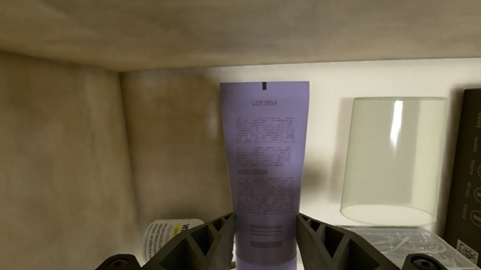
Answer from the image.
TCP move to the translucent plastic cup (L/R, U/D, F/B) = right 2.8 in, then up 1.6 in, then forward 0.4 in
